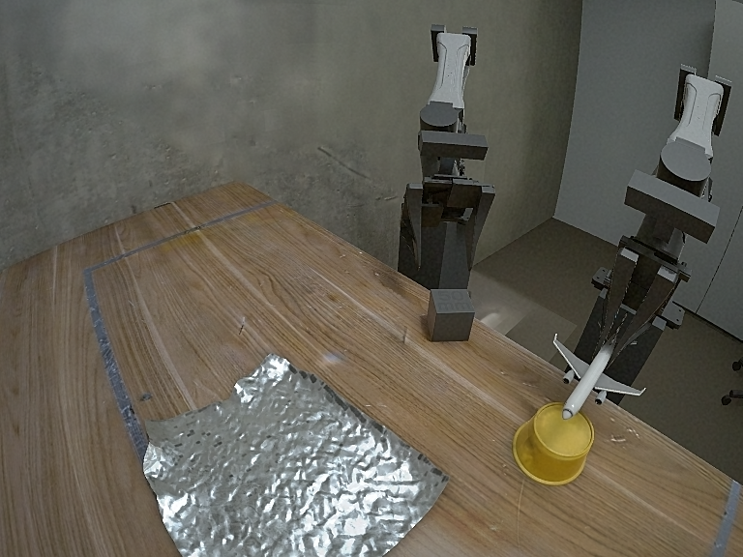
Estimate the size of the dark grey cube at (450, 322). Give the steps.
Physical size ≈ 7.1 cm
Opposite edges: (450, 289), (450, 341)
Size in the image = 341 − 289 = 52 px
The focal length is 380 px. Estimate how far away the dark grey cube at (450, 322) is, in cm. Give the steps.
Depth = focal length × physical size ÷ size in the image = 380 × 7.1 ÷ 52 = 51.9 cm
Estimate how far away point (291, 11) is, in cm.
89.5
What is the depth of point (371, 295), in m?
0.596
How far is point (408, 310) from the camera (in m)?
0.565
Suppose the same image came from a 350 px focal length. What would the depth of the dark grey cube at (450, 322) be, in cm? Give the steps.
Depth = focal length × physical size ÷ size in the image = 350 × 7.1 ÷ 52 = 47.8 cm
